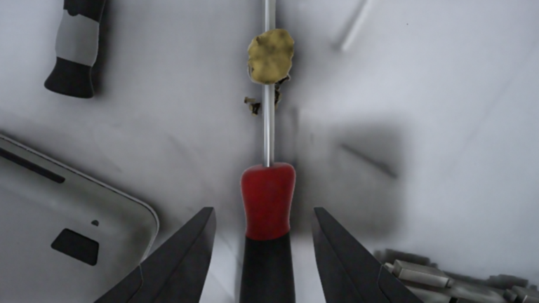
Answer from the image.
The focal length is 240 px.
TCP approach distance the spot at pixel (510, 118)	1.4 inches.
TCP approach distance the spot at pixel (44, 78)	1.6 inches.
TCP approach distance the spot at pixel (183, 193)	1.0 inches.
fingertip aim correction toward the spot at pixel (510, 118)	Right 4.8 inches, up 1.2 inches.
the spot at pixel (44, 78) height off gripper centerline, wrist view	Up 2.0 inches.
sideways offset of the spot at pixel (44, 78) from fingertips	Left 4.1 inches.
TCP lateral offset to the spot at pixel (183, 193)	Left 1.7 inches.
